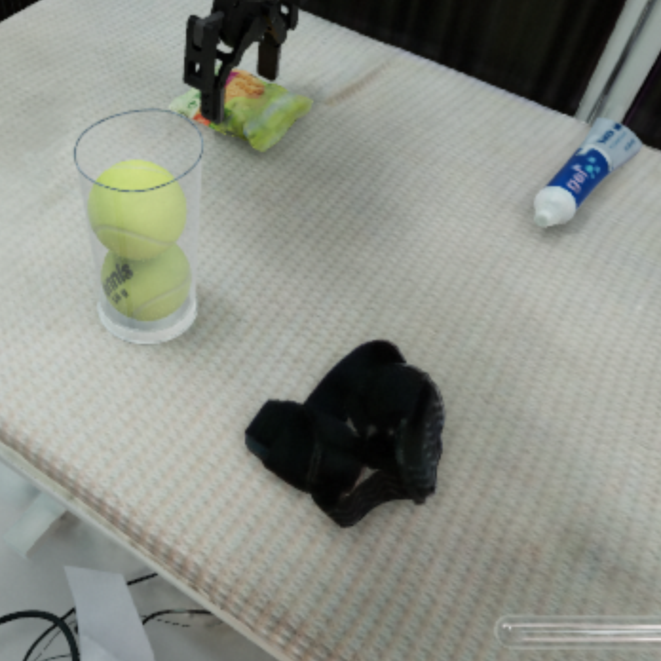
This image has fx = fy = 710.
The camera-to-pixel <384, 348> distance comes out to 20.4 inches.
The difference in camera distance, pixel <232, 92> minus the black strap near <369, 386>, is 8.0 inches.
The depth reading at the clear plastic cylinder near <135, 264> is 17.8 inches.
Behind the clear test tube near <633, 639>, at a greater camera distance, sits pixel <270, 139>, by 9.5 inches.
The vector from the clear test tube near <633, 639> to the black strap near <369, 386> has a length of 8.4 inches.
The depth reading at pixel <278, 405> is 18.9 inches.
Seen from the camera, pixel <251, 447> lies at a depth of 18.4 inches.
